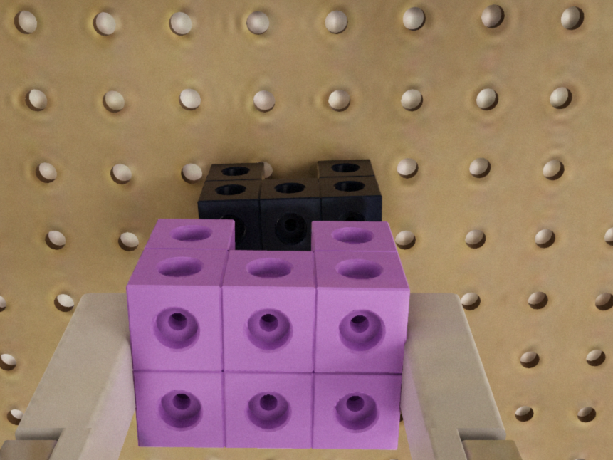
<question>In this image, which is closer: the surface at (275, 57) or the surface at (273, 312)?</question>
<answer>surface at (273, 312)</answer>
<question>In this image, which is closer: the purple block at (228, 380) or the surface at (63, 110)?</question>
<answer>purple block at (228, 380)</answer>
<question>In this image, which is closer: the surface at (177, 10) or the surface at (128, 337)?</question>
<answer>surface at (128, 337)</answer>
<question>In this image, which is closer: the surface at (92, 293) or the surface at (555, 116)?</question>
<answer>surface at (92, 293)</answer>
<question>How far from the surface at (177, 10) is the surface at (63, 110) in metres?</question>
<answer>0.052</answer>
